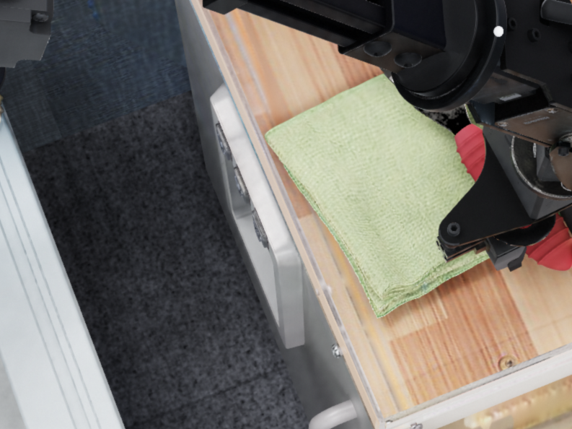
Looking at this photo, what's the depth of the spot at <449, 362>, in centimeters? 79.9 centimeters.
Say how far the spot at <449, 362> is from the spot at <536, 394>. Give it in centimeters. 8.3 centimeters.
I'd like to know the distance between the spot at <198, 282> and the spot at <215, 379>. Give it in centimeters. 7.7 centimeters.
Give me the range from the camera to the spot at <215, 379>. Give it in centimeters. 134.0 centimeters.
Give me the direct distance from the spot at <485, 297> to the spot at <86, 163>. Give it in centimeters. 64.2 centimeters.
